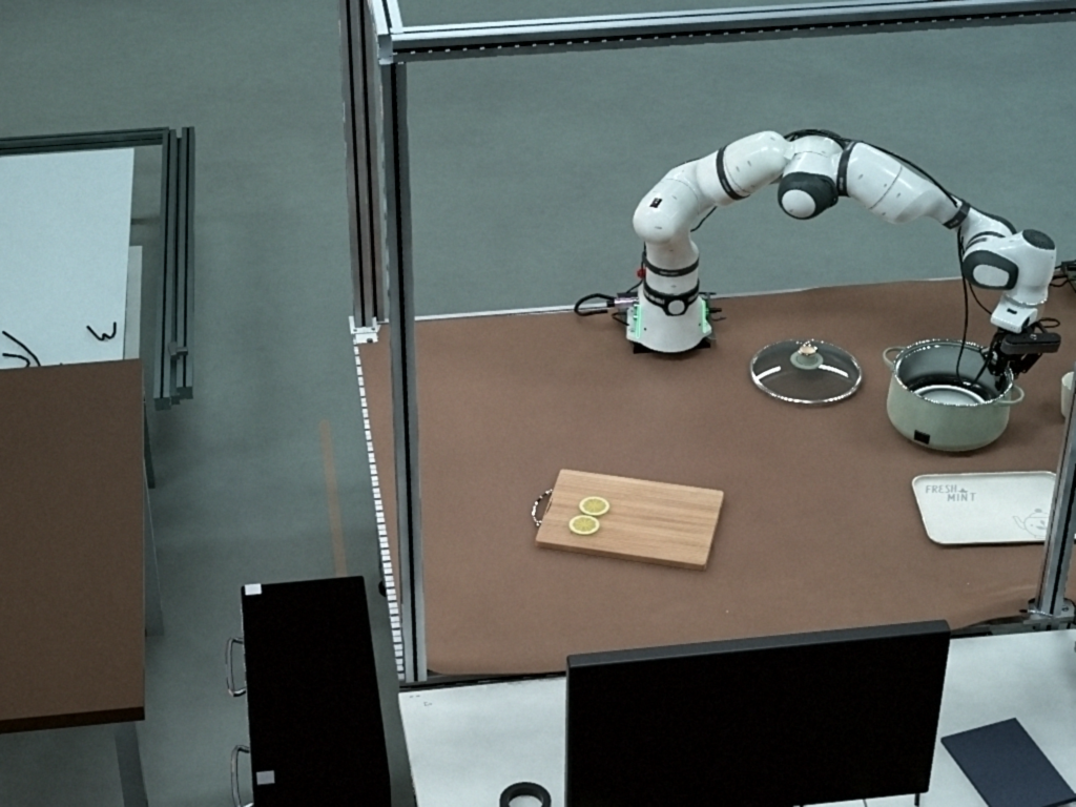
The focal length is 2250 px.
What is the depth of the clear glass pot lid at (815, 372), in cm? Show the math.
True span ≈ 24.4 cm
Opposite edges: (749, 372), (862, 372)
Span in the image = 862 - 749 = 113 px
Depth = focal length · true span / span in the image = 2250 · 24.4 / 113 = 485.8 cm
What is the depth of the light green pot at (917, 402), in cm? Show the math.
True span ≈ 27.3 cm
Opposite edges: (887, 400), (1021, 389)
Span in the image = √((1021 - 887)² + (400 - 389)²) = 134 px
Depth = focal length · true span / span in the image = 2250 · 27.3 / 134 = 458.4 cm
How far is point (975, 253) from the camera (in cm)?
450.5
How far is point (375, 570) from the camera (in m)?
5.494
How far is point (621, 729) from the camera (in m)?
3.495
